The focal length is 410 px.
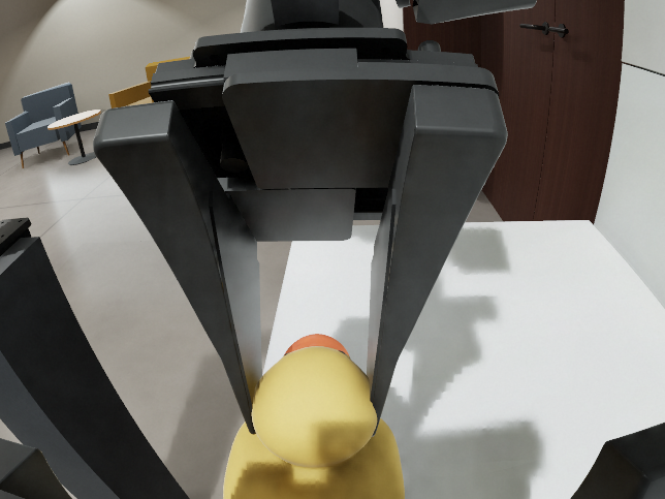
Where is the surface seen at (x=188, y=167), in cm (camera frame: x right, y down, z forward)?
(-3.3, -1.9, 8.8)

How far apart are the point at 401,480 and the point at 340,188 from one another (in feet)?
0.367

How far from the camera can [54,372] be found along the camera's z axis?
0.433 metres

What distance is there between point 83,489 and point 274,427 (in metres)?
0.694

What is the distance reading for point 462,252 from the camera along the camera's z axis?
0.433m

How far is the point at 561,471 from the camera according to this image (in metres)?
0.209

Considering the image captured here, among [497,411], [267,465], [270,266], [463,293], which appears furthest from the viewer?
[270,266]

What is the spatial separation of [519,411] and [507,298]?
0.432 ft

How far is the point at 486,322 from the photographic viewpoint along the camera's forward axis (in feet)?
1.104

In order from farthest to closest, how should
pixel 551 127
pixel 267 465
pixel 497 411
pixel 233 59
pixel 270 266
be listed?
pixel 270 266
pixel 551 127
pixel 497 411
pixel 267 465
pixel 233 59

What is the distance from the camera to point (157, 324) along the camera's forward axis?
1478mm

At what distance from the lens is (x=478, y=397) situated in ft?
0.888

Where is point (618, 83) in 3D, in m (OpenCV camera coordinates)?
(0.834, -0.474, 0.914)

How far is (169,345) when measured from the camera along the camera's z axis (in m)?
1.380

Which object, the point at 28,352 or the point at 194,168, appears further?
the point at 28,352

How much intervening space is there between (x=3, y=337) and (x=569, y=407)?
55.4cm

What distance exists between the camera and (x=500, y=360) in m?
0.299

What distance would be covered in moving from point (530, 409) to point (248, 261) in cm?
23.2

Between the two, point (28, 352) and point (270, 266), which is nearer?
point (28, 352)

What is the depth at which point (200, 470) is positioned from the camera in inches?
37.68

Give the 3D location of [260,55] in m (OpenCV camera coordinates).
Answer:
(-0.016, -0.043, 0.082)

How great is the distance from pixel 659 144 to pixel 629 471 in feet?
1.454

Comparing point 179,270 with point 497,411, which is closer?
point 179,270
